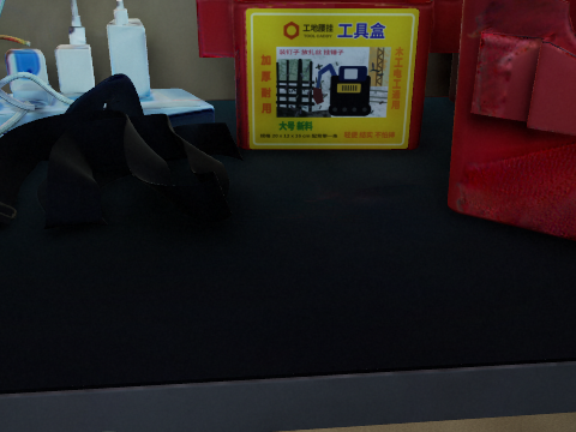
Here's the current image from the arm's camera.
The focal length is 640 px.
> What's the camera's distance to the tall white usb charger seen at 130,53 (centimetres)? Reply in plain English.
Somewhere near 57.1 cm.
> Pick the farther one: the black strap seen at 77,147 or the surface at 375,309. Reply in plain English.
It would be the black strap seen at 77,147.
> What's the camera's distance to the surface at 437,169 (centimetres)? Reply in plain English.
About 48.4 cm.
